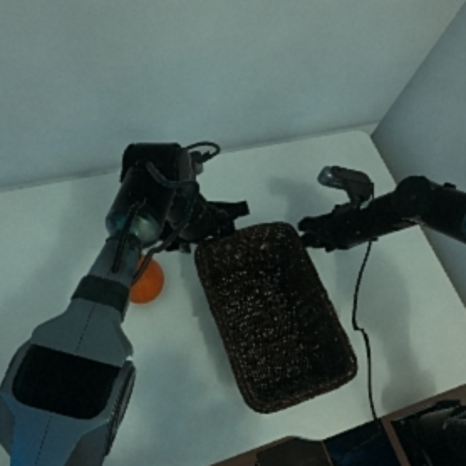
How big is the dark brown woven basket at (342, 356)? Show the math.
Physical size ≈ 30.4 cm
Edges: (243, 228), (307, 400)
Size in the image = √((307 - 243)² + (400 - 228)²) = 184 px
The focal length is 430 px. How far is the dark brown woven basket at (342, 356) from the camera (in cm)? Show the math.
Depth = focal length · physical size / size in the image = 430 · 30.4 / 184 = 71.0 cm
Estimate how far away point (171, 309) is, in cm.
78.4
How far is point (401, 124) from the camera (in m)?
1.00
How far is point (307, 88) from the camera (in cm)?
86.2
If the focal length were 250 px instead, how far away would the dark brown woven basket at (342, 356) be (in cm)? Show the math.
Depth = focal length · physical size / size in the image = 250 · 30.4 / 184 = 41.3 cm
